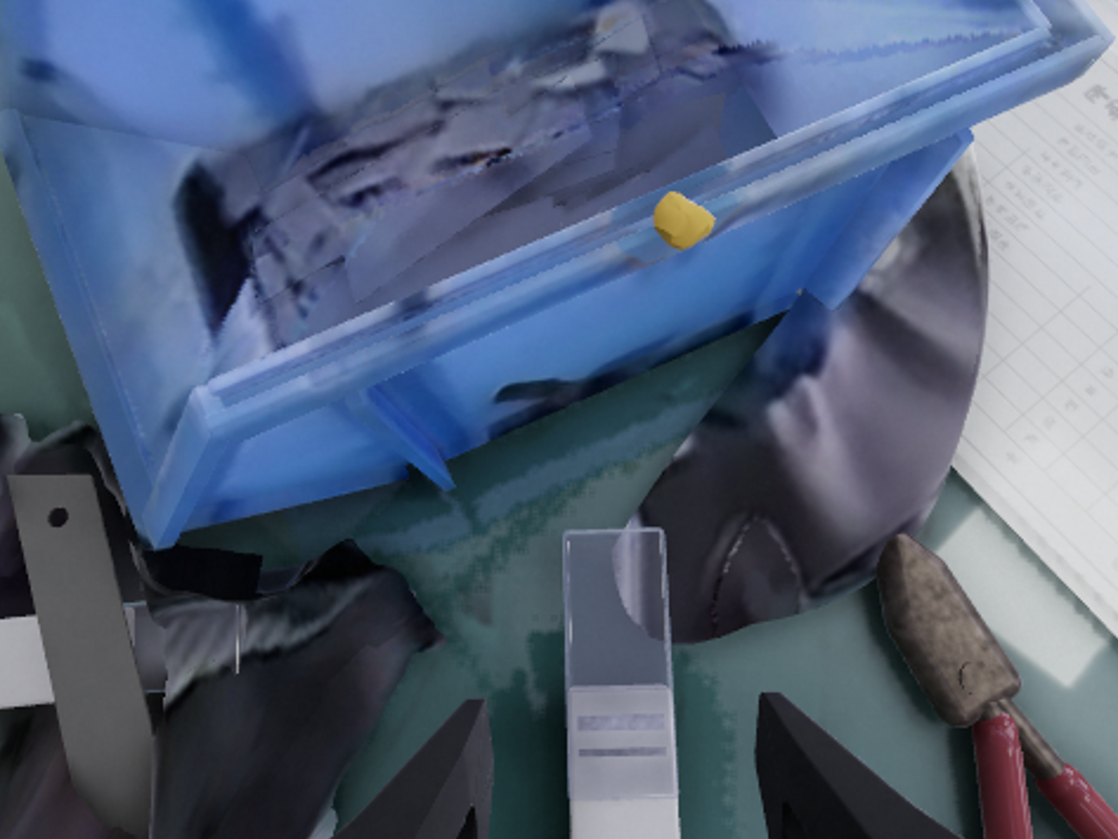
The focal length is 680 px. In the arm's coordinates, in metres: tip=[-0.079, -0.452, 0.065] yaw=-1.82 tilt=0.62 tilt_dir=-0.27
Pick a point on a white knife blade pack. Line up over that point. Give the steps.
White knife blade pack: pixel (606, 672)
Where the gripper would land: (614, 696)
Gap right in the image ≈ -0.002 m
Gap up in the image ≈ 0.005 m
Image right, in the arm's axes = (cos(yaw), sin(yaw)) = (cos(-1.82), sin(-1.82)) = (-0.247, -0.969)
Image up, in the arm's axes = (-sin(yaw), cos(yaw)) = (0.969, -0.247)
Move = gap right · image right + gap up · image up = -0.002 · (-0.247, -0.969) + 0.005 · (0.969, -0.247) = (0.005, 0.001) m
Target = tip + move = (-0.079, -0.452) + (0.005, 0.001) = (-0.074, -0.451) m
Distance to move = √(0.005² + 0.001²) = 0.005 m
Lined up already (within 0.02 m)? 0.005 < 0.02, so yes
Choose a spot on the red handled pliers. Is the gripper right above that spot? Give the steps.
Red handled pliers: pixel (984, 686)
Where the gripper would land: (614, 696)
Gap right in the image ≈ 0.076 m
Gap up in the image ≈ 0.000 m
Image right, in the arm's axes = (cos(yaw), sin(yaw)) = (cos(-1.82), sin(-1.82)) = (-0.247, -0.969)
Image up, in the arm's axes = (-sin(yaw), cos(yaw)) = (0.969, -0.247)
Move = gap right · image right + gap up · image up = 0.076 · (-0.247, -0.969) + 0.000 · (0.969, -0.247) = (-0.019, -0.074) m
Target = tip + move = (-0.079, -0.452) + (-0.019, -0.074) = (-0.098, -0.526) m
Distance to move = √((-0.019)² + (-0.074)²) = 0.076 m
Lined up (within 0.02 m)? 0.076 ≥ 0.02, so no
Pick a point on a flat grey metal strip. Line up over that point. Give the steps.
Flat grey metal strip: pixel (91, 596)
Where the gripper would land: (614, 696)
Gap right in the image ≈ -0.114 m
Gap up in the image ≈ 0.024 m
Image right, in the arm's axes = (cos(yaw), sin(yaw)) = (cos(-1.82), sin(-1.82)) = (-0.247, -0.969)
Image up, in the arm's axes = (-sin(yaw), cos(yaw)) = (0.969, -0.247)
Move = gap right · image right + gap up · image up = -0.114 · (-0.247, -0.969) + 0.024 · (0.969, -0.247) = (0.051, 0.105) m
Target = tip + move = (-0.079, -0.452) + (0.051, 0.105) = (-0.028, -0.347) m
Distance to move = √(0.051² + 0.105²) = 0.117 m
Lined up already (within 0.02 m)? 0.117 ≥ 0.02, so no
